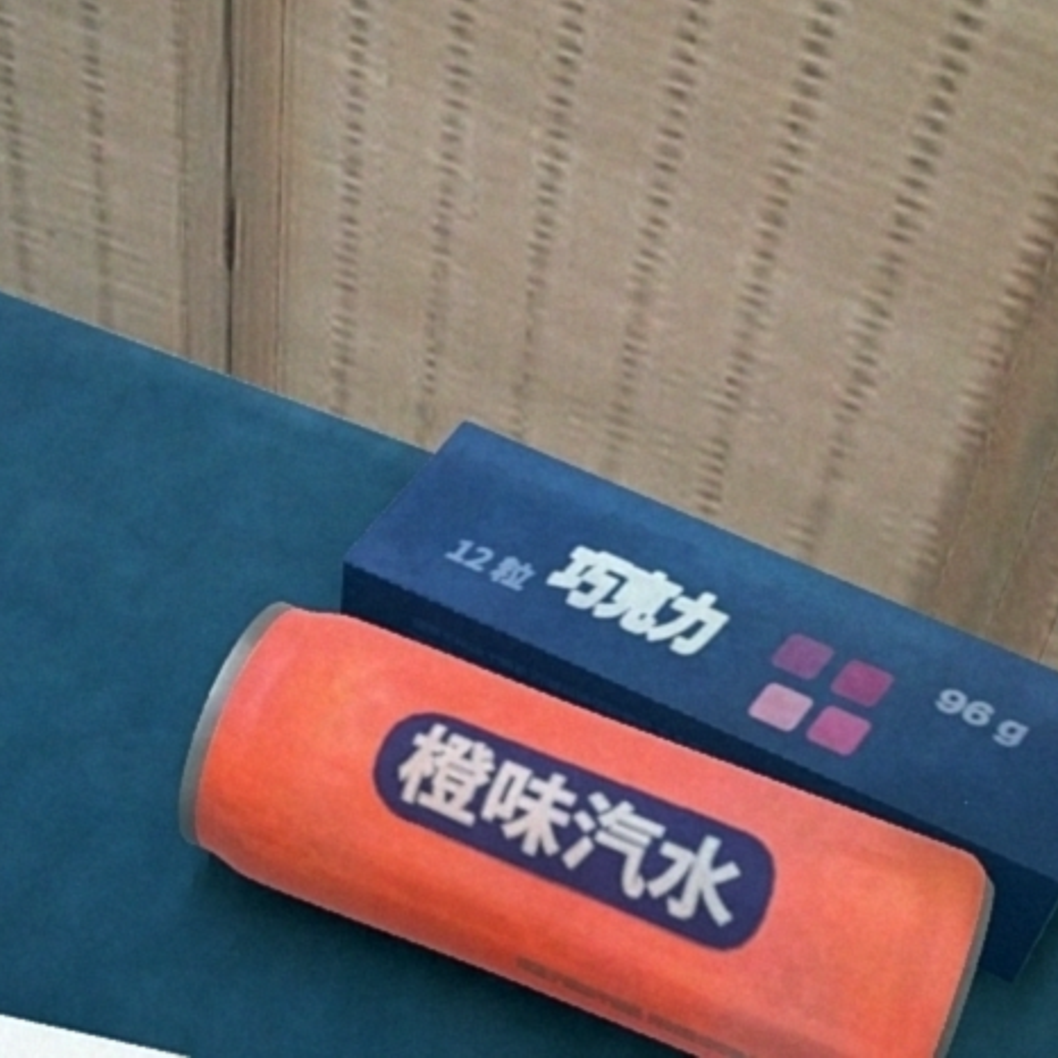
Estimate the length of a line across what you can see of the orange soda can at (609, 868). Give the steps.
True span ~ 15.1 cm
Edges: (202, 713), (964, 1004)
Span in the image = sqrt((964 - 202)**2 + (1004 - 713)**2) = 816 px
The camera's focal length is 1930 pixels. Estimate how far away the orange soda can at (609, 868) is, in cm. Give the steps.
Distance = focal length * true span / span in the image = 1930 * 15.1 / 816 = 35.7 cm
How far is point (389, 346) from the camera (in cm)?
124.2
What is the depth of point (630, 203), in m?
1.077
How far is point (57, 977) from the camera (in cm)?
38.9
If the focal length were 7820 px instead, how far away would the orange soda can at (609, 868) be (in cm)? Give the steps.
Distance = focal length * true span / span in the image = 7820 * 15.1 / 816 = 144.7 cm
